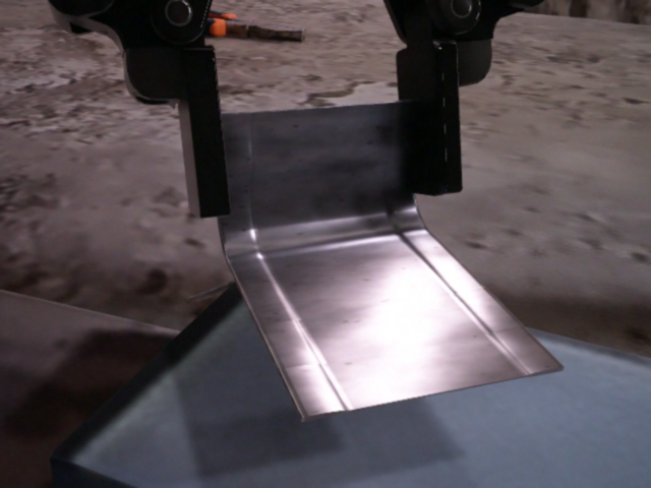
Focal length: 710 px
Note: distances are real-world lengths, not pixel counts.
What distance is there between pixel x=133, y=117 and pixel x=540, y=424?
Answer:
Roughly 37.2cm.
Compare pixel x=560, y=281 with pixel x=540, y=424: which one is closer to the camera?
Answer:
Pretty sure it's pixel x=540, y=424.
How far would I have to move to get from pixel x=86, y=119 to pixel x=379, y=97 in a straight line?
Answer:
Approximately 20.8cm.
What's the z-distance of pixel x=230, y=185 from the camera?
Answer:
It's 17.1cm away.
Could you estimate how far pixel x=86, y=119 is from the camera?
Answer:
That's 45.9cm.
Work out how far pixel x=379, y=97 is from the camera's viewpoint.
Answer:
52.6cm.
